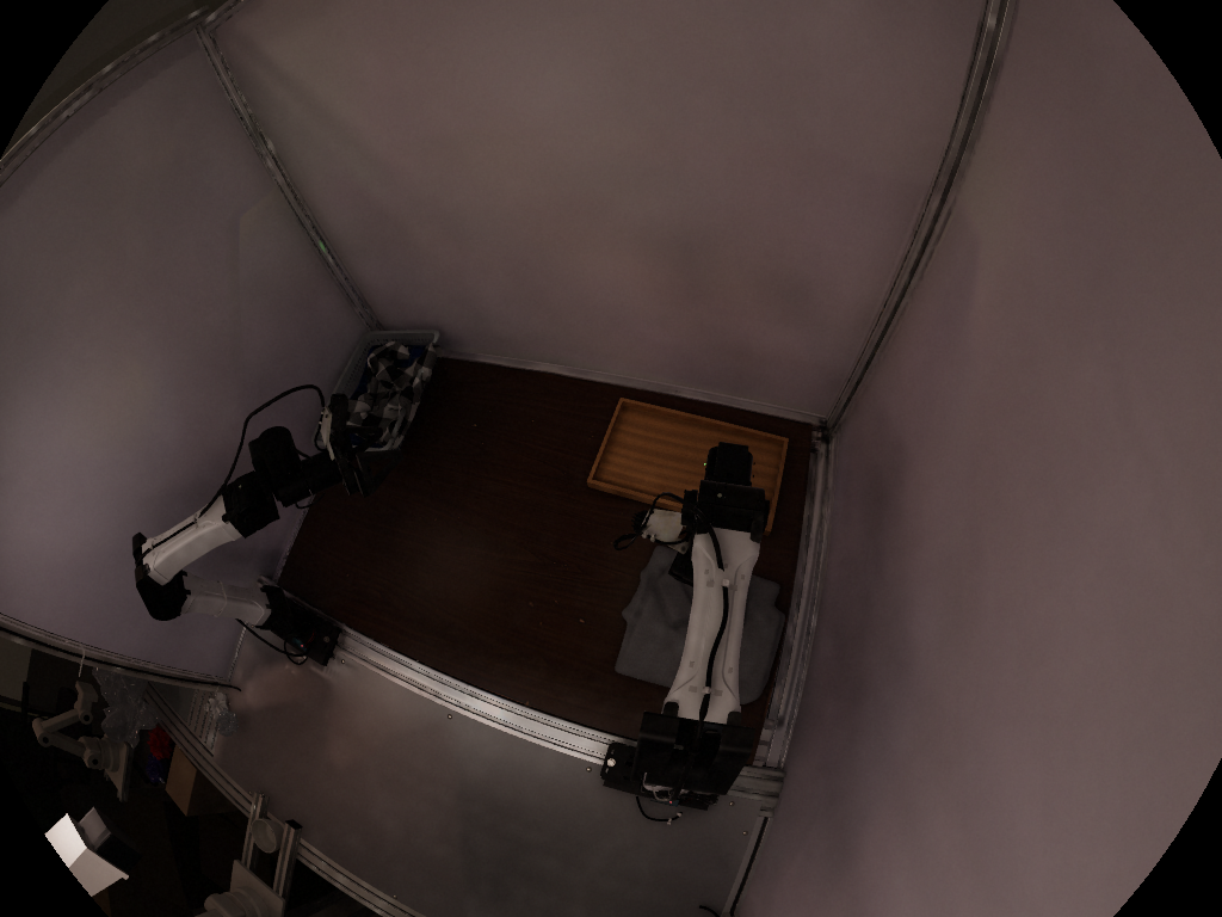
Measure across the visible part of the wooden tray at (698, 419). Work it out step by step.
Actual size ≈ 36.5 cm
Opposite edges: (620, 400), (787, 441)
Apparent size = √((787 − 620)² + (441 − 400)²) = 172 px
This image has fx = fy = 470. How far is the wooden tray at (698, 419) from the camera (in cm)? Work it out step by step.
Depth = focal length × actual size / apparent size = 470 × 36.5 / 172 = 99.7 cm
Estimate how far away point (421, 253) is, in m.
0.884
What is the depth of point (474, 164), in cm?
65.6
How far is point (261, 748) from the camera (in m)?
0.710
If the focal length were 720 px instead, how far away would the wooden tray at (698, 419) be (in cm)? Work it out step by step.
Depth = focal length × actual size / apparent size = 720 × 36.5 / 172 = 152.8 cm
